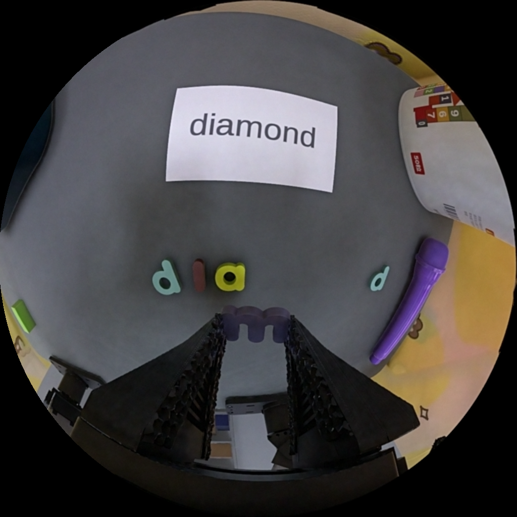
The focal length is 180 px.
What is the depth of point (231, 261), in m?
0.15
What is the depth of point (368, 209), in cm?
14.7
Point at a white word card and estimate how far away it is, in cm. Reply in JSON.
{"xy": [277, 128], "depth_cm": 10.9}
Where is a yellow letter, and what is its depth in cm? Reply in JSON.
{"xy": [239, 286], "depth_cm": 15.1}
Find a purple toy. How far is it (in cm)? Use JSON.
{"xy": [430, 269], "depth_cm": 14.9}
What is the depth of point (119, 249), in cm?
12.8
